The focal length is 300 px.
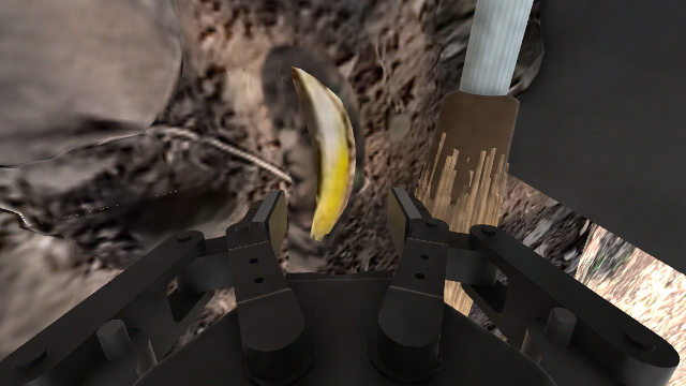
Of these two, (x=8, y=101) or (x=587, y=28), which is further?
(x=587, y=28)

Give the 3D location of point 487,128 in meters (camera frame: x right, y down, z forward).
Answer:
(0.075, -0.034, 0.157)

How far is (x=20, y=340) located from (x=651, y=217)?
11.98 inches

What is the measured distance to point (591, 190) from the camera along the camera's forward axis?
0.666 ft

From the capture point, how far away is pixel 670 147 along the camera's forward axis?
16.2 centimetres

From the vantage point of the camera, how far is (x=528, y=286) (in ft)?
0.271

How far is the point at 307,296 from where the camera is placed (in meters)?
0.078

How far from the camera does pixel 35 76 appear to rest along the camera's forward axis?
6.7 cm

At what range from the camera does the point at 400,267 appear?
7.9 cm

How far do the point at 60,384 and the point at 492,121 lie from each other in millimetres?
180

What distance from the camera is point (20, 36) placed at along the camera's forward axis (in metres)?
0.062

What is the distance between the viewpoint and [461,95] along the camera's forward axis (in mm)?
162

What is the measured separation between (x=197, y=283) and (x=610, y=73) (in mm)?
251

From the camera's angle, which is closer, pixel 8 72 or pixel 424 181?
pixel 8 72

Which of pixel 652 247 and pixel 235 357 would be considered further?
pixel 652 247

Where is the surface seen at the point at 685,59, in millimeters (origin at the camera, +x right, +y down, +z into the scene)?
(173, -67, 153)

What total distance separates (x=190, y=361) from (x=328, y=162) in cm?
13.9
